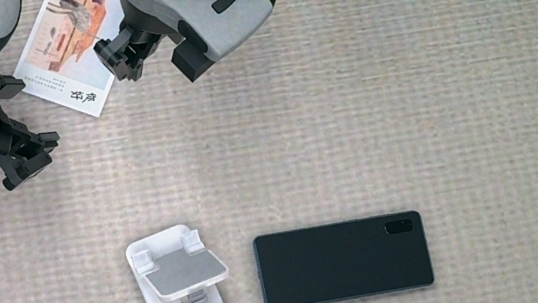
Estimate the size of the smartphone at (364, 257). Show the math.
Physical span ≈ 16.2 cm
Endpoints: (258, 275), (427, 247)
Apparent span = sqrt((427 - 258)^2 + (275 - 247)^2) = 171 px
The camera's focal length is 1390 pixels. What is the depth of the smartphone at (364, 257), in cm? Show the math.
Depth = focal length * physical span / apparent span = 1390 * 16.2 / 171 = 131.7 cm
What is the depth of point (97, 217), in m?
1.310
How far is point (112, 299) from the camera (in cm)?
129.3
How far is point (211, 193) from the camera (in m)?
1.319
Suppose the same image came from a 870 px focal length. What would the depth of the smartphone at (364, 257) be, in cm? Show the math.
Depth = focal length * physical span / apparent span = 870 * 16.2 / 171 = 82.4 cm
